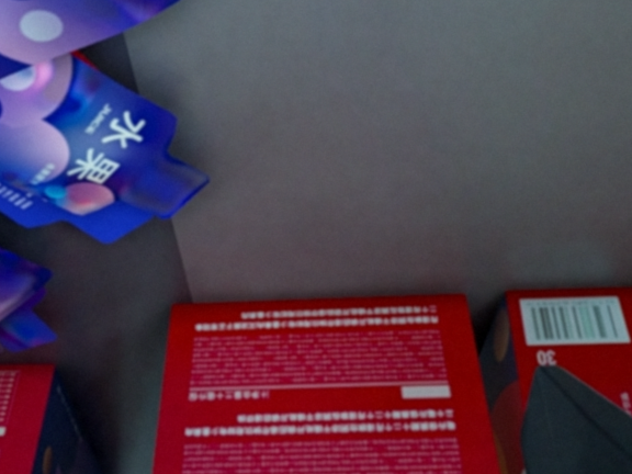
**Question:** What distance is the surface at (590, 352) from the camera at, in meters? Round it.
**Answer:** 0.42 meters from the camera.

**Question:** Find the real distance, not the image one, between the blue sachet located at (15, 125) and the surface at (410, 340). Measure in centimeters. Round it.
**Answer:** Best guess: 21 centimeters.

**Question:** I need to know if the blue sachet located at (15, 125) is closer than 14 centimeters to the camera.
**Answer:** no

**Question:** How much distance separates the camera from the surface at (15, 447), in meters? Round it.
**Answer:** Estimated at 0.46 meters.

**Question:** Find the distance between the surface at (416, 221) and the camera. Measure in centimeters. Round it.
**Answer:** 40 centimeters or so.

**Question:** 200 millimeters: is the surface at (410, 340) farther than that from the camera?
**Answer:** yes

